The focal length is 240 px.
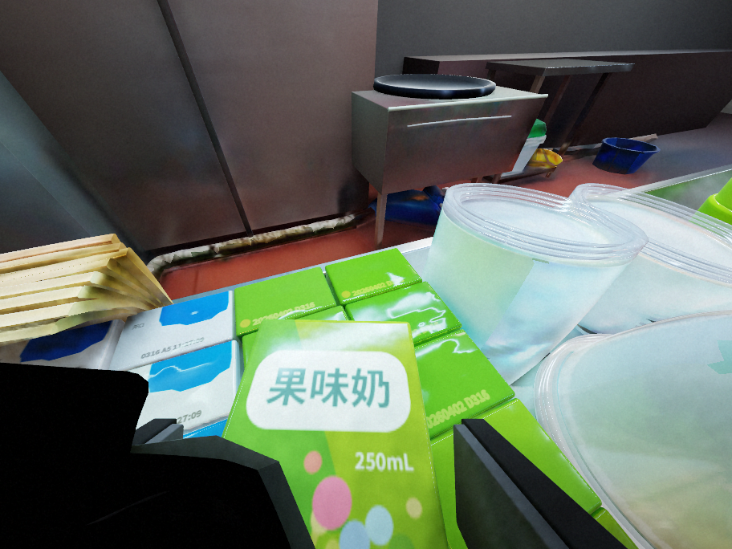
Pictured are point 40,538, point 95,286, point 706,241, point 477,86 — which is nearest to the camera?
point 40,538

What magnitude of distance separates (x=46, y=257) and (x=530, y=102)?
152.4cm

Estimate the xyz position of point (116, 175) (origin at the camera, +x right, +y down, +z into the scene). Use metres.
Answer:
(-1.105, -0.439, 0.971)

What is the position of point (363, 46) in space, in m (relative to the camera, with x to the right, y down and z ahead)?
(-0.018, -1.007, 1.031)

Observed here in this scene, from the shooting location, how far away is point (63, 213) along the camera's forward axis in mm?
807

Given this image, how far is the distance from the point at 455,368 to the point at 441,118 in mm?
1117

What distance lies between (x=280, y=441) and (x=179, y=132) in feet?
4.47

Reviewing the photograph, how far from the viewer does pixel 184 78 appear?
0.87 m

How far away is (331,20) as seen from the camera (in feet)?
3.06

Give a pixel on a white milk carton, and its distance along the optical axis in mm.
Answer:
(136, 351), 129 mm

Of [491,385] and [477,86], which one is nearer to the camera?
[491,385]

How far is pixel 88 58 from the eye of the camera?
2.440 feet

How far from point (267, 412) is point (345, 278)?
110mm

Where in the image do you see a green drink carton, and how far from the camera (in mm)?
(387, 278), 179 mm

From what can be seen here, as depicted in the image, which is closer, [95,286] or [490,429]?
[490,429]

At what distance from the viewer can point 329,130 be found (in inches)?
47.25

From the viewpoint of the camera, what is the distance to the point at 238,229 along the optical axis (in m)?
1.36

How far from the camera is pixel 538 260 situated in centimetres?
13.7

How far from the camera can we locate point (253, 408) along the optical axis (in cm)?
7.6
